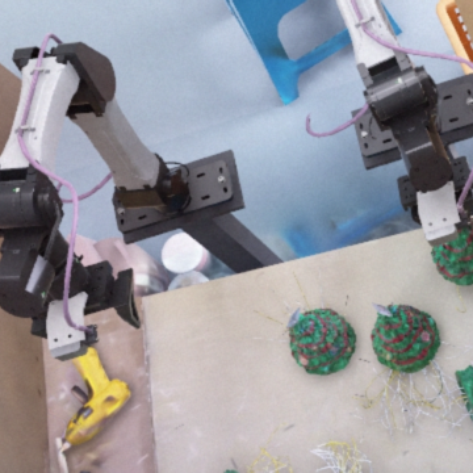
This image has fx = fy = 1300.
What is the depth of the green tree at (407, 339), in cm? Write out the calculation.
Actual size ≈ 10.2 cm
Opposite edges: (377, 356), (435, 324)
Size in pixels = sqrt((435 - 377)^2 + (356 - 324)^2) = 66 px
Distance = focal length * actual size / size in pixels = 1300 * 10.2 / 66 = 200.9 cm
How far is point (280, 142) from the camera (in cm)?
295.4
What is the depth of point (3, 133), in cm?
215.3
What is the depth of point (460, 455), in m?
1.94
